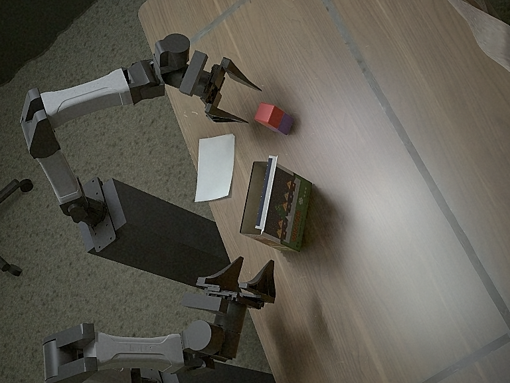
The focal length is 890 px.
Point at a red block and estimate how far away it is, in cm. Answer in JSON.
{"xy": [267, 111], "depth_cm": 192.1}
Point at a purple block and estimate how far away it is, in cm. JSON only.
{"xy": [285, 124], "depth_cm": 195.8}
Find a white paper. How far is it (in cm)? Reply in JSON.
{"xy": [216, 175], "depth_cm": 205.8}
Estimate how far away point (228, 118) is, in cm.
193.1
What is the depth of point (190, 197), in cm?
325.3
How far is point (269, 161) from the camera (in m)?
1.73
